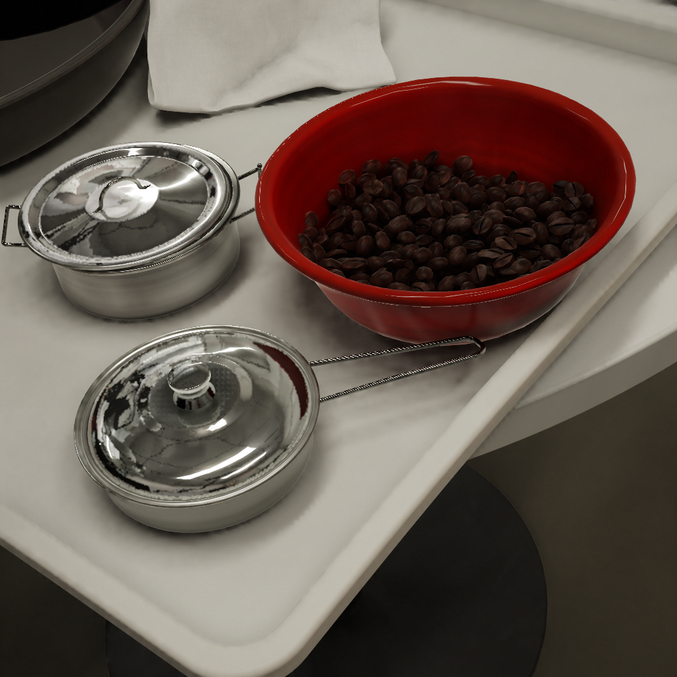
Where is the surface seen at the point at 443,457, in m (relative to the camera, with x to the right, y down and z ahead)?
(0.039, 0.044, 0.443)

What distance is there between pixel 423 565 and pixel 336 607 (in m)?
0.924

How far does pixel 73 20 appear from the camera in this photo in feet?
0.401

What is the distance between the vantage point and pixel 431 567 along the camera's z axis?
1.308m

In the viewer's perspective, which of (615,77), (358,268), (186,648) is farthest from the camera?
(615,77)

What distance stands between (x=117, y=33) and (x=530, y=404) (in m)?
0.313

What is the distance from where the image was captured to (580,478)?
1400 millimetres

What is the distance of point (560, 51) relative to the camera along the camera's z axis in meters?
0.689

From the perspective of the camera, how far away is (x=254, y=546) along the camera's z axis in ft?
1.499

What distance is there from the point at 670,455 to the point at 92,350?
100.4 centimetres

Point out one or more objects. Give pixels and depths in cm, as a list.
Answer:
- lidded metal cookware (249, 385): 46.8 cm
- steel lidded container (190, 272): 54.9 cm

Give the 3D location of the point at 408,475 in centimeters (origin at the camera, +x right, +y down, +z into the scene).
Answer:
(2.6, 5.0, 43.9)

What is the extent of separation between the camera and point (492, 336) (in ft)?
1.663

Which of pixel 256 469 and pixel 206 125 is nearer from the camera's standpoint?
pixel 256 469

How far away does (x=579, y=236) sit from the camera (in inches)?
20.35

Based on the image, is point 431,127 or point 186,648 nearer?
point 186,648

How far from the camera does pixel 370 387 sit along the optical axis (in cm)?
47.9

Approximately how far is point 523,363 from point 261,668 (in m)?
0.161
